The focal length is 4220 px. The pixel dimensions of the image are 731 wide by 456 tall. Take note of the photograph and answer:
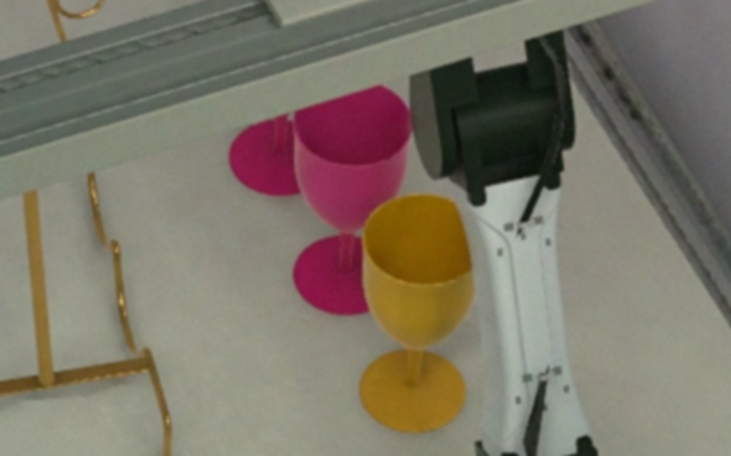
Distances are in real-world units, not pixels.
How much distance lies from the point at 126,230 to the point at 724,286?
44.2cm

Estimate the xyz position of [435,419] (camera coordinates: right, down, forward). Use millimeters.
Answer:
(49, 135, 2979)

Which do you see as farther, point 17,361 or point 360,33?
point 17,361

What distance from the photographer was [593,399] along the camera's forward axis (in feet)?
9.841

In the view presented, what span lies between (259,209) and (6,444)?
28.3 centimetres

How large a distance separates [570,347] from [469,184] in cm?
38.8

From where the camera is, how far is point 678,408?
2.997 metres

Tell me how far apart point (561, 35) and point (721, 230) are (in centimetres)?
55.0

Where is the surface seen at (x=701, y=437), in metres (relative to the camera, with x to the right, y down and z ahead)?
(0.238, 0.148, 2.981)

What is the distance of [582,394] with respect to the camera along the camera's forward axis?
9.850 ft

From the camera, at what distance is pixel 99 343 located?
118.77 inches

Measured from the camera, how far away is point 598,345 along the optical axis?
3032 mm

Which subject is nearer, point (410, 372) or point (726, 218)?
point (410, 372)

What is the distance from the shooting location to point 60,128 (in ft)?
6.079

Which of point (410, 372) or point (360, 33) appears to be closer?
point (360, 33)

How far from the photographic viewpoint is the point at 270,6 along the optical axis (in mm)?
1873

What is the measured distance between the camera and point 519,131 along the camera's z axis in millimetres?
2668

